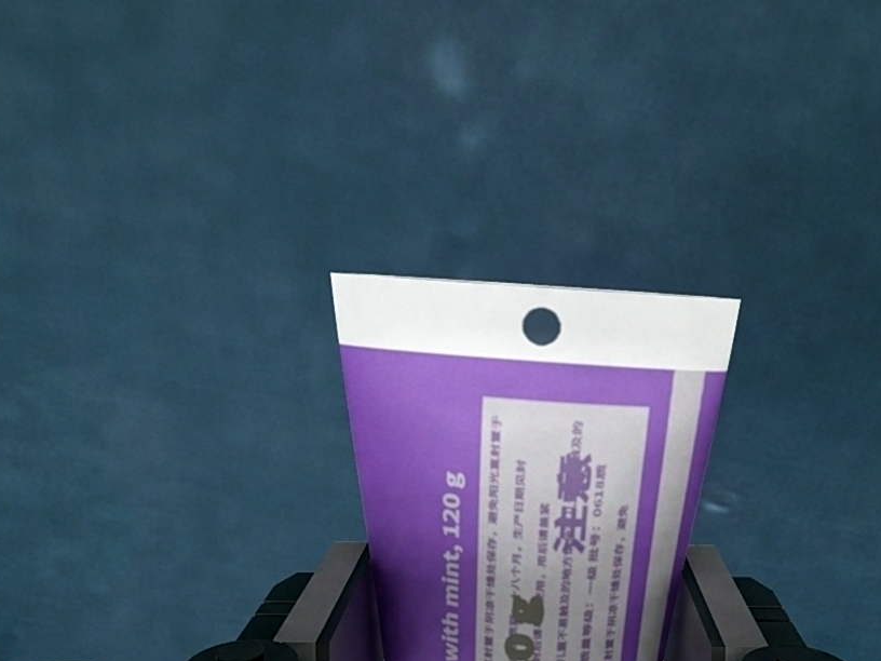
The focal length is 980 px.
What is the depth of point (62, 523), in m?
0.349
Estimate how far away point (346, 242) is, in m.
0.308
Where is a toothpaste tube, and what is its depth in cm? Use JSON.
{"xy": [523, 543], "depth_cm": 12.9}
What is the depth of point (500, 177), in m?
0.300
